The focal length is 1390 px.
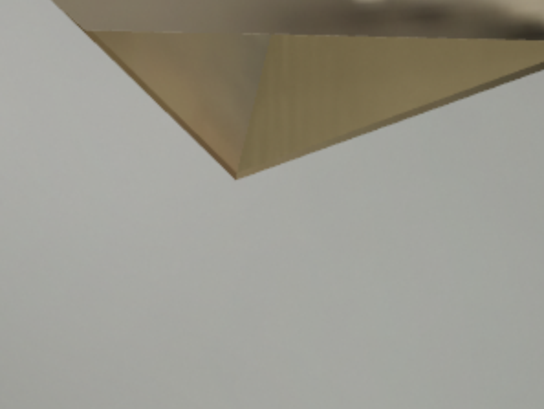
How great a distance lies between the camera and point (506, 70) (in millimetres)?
731

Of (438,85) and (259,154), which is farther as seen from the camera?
(259,154)

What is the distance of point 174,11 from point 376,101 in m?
0.13

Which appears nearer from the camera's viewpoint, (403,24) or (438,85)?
(403,24)

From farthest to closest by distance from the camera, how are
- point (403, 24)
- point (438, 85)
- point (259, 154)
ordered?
1. point (259, 154)
2. point (438, 85)
3. point (403, 24)

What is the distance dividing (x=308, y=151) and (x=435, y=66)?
8.9 centimetres

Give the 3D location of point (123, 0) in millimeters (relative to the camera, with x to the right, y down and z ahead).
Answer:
(-77, -106, 731)

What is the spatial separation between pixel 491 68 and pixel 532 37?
0.145ft

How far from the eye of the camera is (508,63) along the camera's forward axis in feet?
2.41

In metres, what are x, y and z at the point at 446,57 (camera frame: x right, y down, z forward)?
(0.097, -0.082, 0.771)

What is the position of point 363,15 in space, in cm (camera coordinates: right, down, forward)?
(4.7, -9.6, 70.9)

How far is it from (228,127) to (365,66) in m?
0.09

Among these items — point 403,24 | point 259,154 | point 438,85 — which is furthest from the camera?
point 259,154

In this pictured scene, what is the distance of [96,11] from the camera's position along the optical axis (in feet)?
2.43

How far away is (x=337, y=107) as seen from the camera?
807 mm

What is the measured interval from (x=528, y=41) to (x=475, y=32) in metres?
0.04

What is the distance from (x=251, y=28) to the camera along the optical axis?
730 millimetres

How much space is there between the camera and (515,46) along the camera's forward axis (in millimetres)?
739

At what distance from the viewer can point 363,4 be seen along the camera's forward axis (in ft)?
2.31

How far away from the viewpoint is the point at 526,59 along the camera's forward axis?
0.73m

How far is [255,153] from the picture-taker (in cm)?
83.1
